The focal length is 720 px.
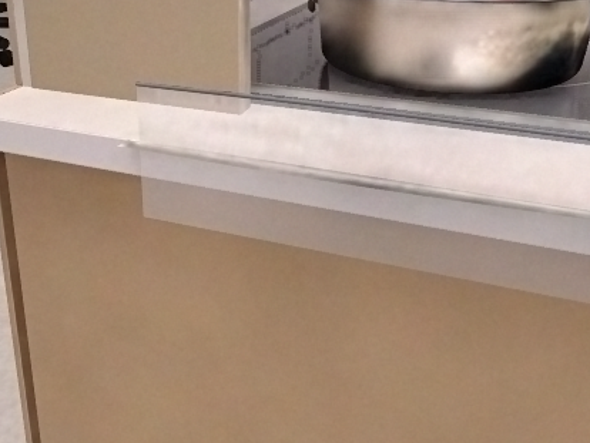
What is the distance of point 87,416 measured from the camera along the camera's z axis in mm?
261

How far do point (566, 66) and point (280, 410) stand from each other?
0.448ft

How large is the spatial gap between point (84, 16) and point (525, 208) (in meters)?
0.14

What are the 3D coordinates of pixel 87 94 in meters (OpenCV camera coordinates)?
(-0.066, -0.040, 0.224)

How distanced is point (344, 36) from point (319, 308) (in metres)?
0.09

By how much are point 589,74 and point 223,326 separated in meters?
0.15

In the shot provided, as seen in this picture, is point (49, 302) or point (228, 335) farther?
point (49, 302)

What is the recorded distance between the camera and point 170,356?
0.24m

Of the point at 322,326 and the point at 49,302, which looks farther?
the point at 49,302

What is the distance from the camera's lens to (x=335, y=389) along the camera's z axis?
21.8 cm

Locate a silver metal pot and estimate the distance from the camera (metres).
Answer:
(516, 29), 0.204 metres

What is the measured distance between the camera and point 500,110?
0.21 metres

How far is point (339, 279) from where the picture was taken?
0.20m

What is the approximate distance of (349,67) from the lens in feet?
0.75

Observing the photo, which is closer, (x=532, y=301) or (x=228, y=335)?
(x=532, y=301)

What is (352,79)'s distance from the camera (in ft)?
0.76

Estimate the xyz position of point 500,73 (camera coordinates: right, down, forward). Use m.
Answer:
(0.060, -0.043, 0.210)

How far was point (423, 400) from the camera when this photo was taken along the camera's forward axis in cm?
21.0
